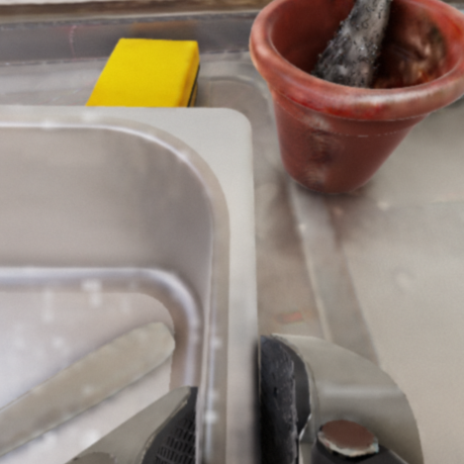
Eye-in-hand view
To line up with the grey steel wool scourer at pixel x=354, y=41, the gripper must shift right.
Moving straight along its axis, the tool tip reaches the level of the grey steel wool scourer after 106 millimetres.
